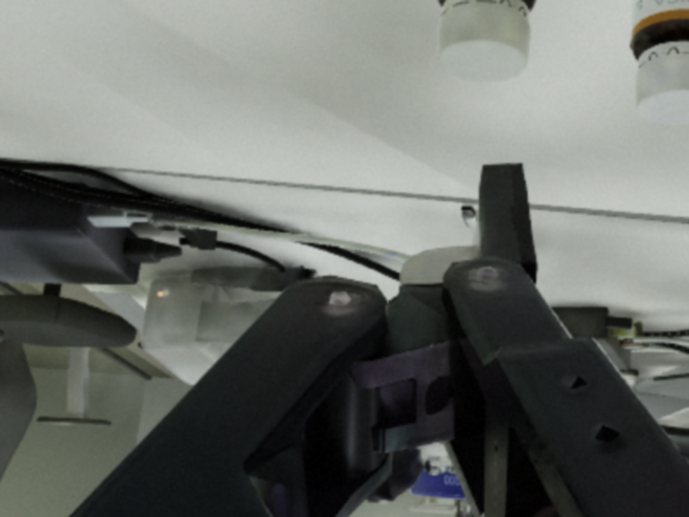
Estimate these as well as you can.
- camera-to-spot at pixel (x=495, y=155) distance: 49.0 cm
- the power brick @ (x=33, y=245) depth estimate: 62.5 cm
- the spot at pixel (x=236, y=431) depth: 9.9 cm
- nearest pick (the spot at pixel (x=167, y=39), the spot at pixel (x=457, y=370)): the spot at pixel (x=457, y=370)
